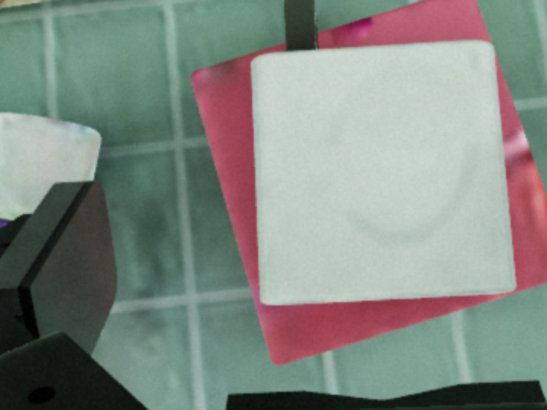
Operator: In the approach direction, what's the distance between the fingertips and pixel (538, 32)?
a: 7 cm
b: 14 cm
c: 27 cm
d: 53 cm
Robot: b: 14 cm
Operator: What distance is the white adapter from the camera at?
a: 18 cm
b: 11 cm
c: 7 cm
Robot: a: 18 cm
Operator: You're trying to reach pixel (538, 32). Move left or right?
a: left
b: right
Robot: b: right
